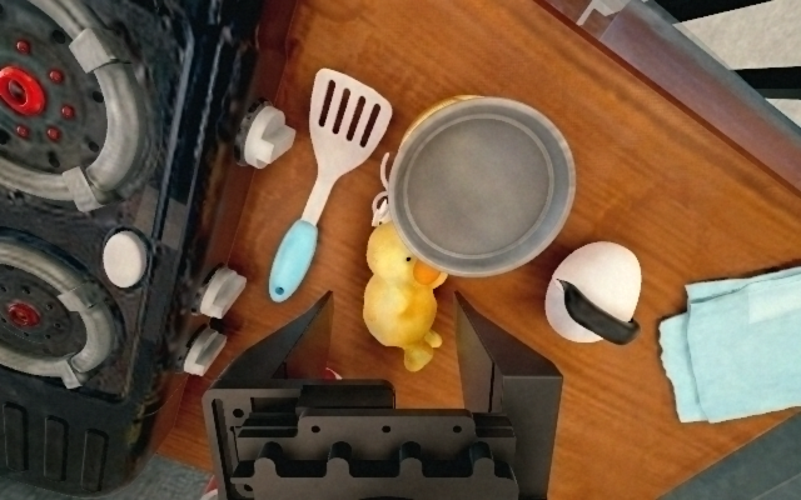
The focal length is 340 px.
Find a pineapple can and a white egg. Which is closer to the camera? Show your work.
Pineapple can: at (481, 186), depth ≈ 12.5 cm
White egg: at (588, 285), depth ≈ 16.2 cm
Compare the depths: 12.5 < 16.2
Closer: pineapple can
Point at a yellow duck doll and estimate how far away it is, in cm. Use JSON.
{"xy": [402, 324], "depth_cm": 16.7}
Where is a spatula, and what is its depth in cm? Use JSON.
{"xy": [294, 255], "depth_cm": 18.6}
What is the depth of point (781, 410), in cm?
23.4
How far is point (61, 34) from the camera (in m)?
0.12
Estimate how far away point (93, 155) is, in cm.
13.3
